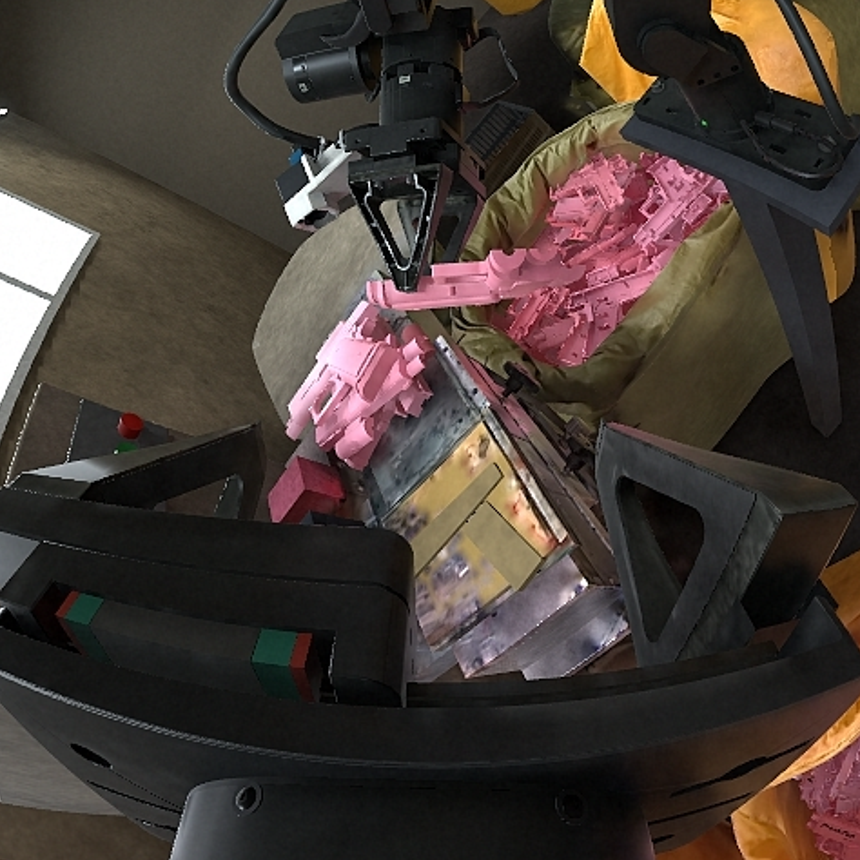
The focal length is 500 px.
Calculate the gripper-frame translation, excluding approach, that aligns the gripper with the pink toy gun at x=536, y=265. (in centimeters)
5.0 centimeters to the right and 2.8 centimeters up
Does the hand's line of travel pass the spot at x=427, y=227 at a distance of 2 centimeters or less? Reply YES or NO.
NO
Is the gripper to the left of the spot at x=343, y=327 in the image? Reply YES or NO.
NO
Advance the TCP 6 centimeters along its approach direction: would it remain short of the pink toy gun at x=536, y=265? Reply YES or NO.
YES
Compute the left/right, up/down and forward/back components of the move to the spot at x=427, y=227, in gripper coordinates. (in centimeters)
0.3 centimeters to the left, 3.8 centimeters up and 18.7 centimeters forward
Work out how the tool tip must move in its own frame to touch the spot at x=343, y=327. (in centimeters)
8.3 centimeters to the left, 6.8 centimeters down and 32.5 centimeters forward
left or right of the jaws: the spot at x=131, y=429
left
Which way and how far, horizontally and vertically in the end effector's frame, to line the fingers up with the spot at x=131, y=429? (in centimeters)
26.1 centimeters to the left and 12.0 centimeters down
